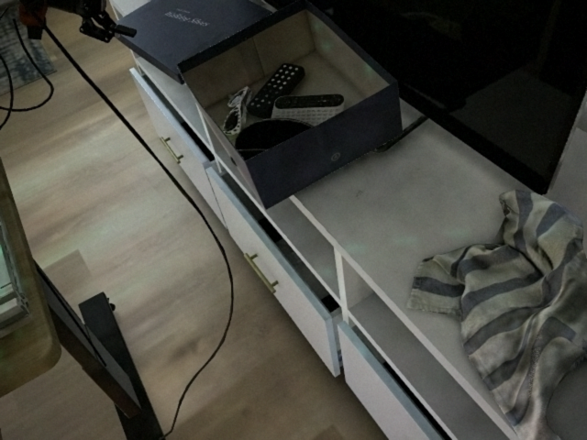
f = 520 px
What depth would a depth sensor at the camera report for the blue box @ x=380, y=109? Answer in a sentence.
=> Relative to the camera, the blue box @ x=380, y=109 sits at a depth of 81 cm.
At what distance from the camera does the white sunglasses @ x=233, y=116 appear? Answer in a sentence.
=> Along the camera's viewing axis, the white sunglasses @ x=233, y=116 are 97 cm out.
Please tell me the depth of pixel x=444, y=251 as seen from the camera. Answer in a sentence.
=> Along the camera's viewing axis, pixel x=444, y=251 is 75 cm out.
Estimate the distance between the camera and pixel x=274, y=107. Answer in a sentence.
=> The camera is separated from pixel x=274, y=107 by 95 cm.
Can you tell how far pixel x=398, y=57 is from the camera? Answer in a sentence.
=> From the lens, pixel x=398, y=57 is about 88 cm away.
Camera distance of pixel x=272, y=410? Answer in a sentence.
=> The camera sees pixel x=272, y=410 at a depth of 124 cm.
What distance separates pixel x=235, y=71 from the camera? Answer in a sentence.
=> The picture puts pixel x=235, y=71 at a depth of 101 cm.
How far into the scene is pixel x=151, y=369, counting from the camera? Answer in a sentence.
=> Pixel x=151, y=369 is at a depth of 135 cm.
